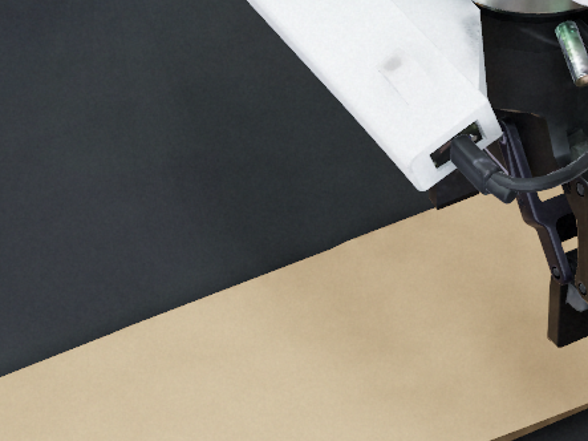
Q1. How much deeper does the spot at pixel (x=347, y=271) sit in the image than the spot at pixel (x=487, y=28)?
a) 0.9 feet
b) 0.5 feet
A1. a)

Q2. the spot at pixel (x=20, y=179) further than 8 feet from cam
a) No
b) Yes
A2. a)

Q3. Give me the direct distance from the spot at pixel (x=185, y=364) to the spot at pixel (x=347, y=172).
a) 0.1 feet
b) 0.5 feet
c) 0.2 feet
A3. b)

Q4. Find the depth of the spot at pixel (x=88, y=283).
a) 1.5 feet
b) 5.1 feet
c) 9.3 feet
d) 2.8 feet
A4. b)

Q5. Checking: how far is the spot at pixel (x=20, y=179) from the spot at pixel (x=88, y=283)?
a) 0.4 feet
b) 0.2 feet
c) 0.3 feet
A5. c)

Q6. please estimate depth for the spot at pixel (x=442, y=306)
a) 2.3 feet
b) 1.0 feet
c) 10.9 feet
d) 5.0 feet
A6. d)

Q7. How far into the scene is the spot at pixel (x=347, y=172), counting from the camera?
a) 3.0 feet
b) 5.3 feet
A7. b)

